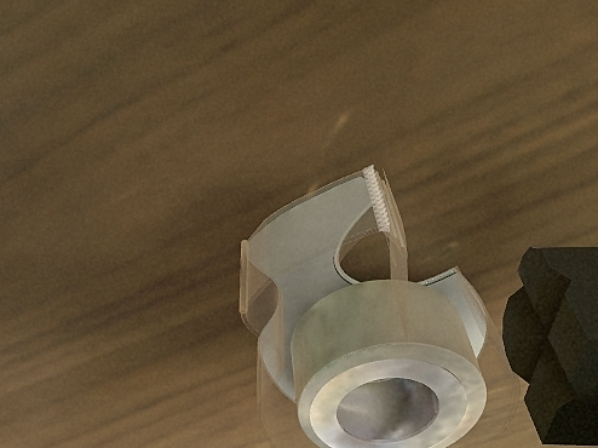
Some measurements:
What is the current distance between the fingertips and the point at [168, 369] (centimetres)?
10.6

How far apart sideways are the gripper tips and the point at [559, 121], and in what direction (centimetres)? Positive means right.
+7.1

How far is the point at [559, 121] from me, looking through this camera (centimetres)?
15.2

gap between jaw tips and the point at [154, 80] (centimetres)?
6.1

